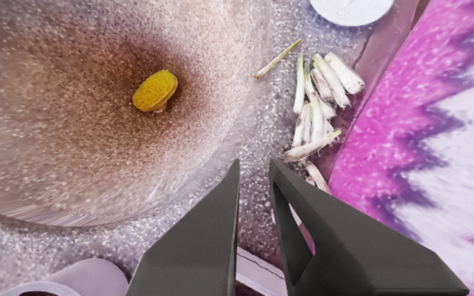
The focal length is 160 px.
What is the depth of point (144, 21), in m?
0.38
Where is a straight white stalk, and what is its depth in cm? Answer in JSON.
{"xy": [299, 106], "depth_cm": 18.5}
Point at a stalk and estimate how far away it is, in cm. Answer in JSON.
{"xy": [260, 72], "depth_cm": 19.0}
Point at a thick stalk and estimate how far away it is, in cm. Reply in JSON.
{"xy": [346, 79], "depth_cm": 18.5}
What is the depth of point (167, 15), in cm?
36.0
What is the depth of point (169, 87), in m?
0.40
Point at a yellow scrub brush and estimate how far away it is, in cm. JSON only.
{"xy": [158, 81], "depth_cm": 39.9}
